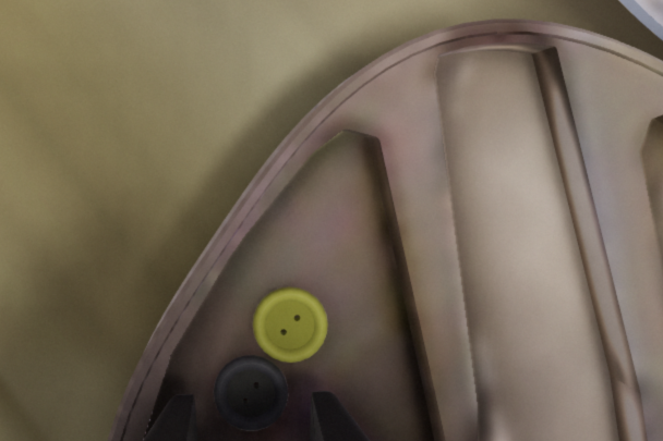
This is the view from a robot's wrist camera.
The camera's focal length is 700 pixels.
The true width of the yellow button at [305, 327] is 1.1 cm.
The real width of the grey button at [257, 409] is roughly 1.1 cm.
A straight line from the yellow button at [305, 327] to the grey button at [257, 409] would be 1.5 cm long.
